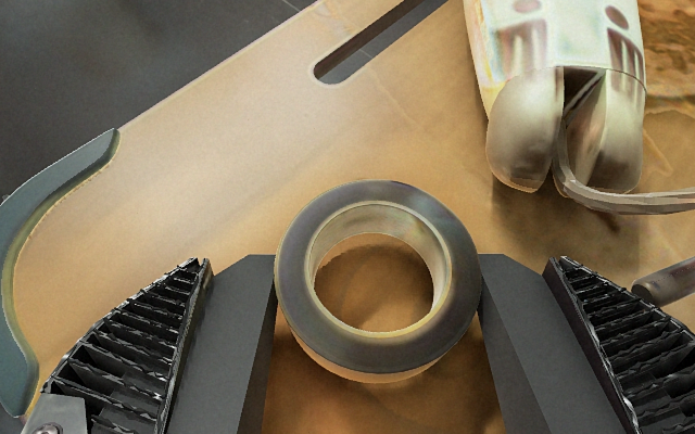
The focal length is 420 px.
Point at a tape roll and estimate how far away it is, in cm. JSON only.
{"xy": [349, 361], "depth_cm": 10.0}
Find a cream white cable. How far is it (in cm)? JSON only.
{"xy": [609, 200], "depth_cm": 11.1}
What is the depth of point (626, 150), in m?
0.125
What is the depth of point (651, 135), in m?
0.173
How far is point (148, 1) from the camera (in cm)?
100.8
